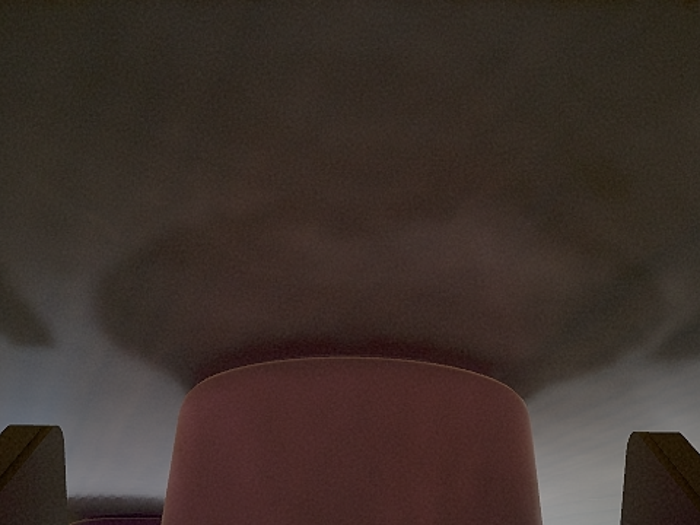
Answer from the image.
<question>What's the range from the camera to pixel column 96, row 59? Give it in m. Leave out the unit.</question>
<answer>0.074</answer>
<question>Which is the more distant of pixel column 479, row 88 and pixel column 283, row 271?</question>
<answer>pixel column 283, row 271</answer>
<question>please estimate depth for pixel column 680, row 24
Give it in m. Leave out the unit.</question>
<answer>0.068</answer>
